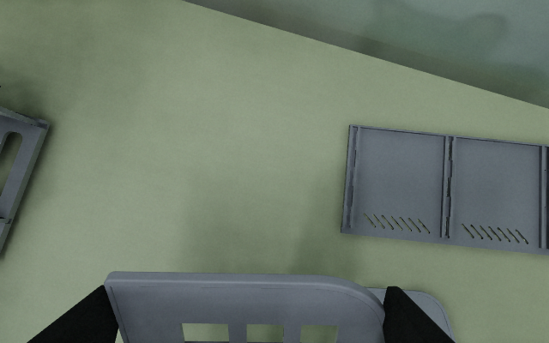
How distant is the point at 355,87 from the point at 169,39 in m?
0.17

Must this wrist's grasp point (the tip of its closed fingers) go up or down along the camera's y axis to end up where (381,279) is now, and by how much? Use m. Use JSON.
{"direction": "down", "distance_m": 0.047}

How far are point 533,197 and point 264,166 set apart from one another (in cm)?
22.0

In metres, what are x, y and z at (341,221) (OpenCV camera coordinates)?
(0.054, 0.040, 0.292)

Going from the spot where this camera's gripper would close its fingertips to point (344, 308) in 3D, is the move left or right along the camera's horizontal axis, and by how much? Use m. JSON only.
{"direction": "right", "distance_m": 0.028}

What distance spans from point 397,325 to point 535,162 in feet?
0.90

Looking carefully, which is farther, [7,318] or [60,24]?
[60,24]

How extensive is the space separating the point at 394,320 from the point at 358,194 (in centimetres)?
19.9

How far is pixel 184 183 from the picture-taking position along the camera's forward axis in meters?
0.30

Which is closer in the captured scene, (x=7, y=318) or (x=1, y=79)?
(x=7, y=318)

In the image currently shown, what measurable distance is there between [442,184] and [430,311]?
0.10 m

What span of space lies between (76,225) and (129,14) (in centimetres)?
18.6

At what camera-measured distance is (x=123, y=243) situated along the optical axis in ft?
0.96

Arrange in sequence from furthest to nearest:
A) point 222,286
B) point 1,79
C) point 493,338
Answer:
point 1,79 → point 493,338 → point 222,286

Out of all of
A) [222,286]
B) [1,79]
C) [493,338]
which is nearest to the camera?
[222,286]

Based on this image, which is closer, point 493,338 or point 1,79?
point 493,338

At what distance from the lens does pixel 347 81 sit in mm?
311

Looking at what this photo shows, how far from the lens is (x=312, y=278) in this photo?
0.10 m

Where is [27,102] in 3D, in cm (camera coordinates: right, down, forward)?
(-20.8, -5.8, 30.8)

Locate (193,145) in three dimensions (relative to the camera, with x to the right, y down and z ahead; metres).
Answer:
(-0.067, -0.022, 0.303)

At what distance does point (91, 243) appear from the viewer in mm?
292

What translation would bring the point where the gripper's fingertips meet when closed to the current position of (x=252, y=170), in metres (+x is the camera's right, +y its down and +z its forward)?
(-0.011, -0.040, 0.190)

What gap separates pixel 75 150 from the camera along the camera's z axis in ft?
0.99

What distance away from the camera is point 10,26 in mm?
318

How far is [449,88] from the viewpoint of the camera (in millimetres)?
310

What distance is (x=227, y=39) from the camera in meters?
0.32

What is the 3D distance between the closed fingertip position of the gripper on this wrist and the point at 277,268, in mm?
184
